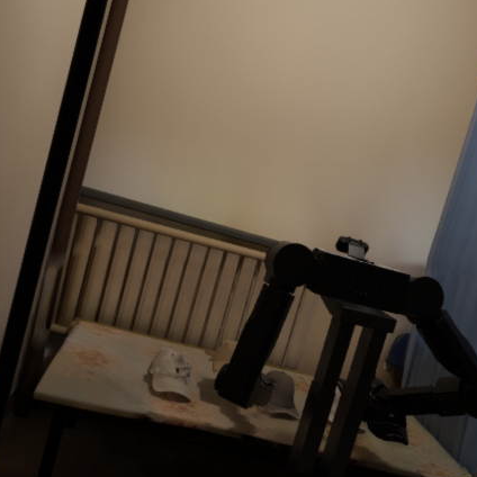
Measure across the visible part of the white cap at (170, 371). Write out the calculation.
True size: about 14.5 cm
Endpoints: (149, 365), (188, 377)
Size in pixels = sqrt((188 - 149)^2 + (377 - 365)^2) = 41 px
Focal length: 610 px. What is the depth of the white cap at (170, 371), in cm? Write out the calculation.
Distance = focal length * true size / size in pixels = 610 * 14.5 / 41 = 215.7 cm
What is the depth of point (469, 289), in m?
2.437
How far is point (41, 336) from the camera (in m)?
2.740
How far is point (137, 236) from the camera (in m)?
2.809
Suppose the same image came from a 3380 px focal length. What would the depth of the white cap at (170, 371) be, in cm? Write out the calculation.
Distance = focal length * true size / size in pixels = 3380 * 14.5 / 41 = 1195.4 cm
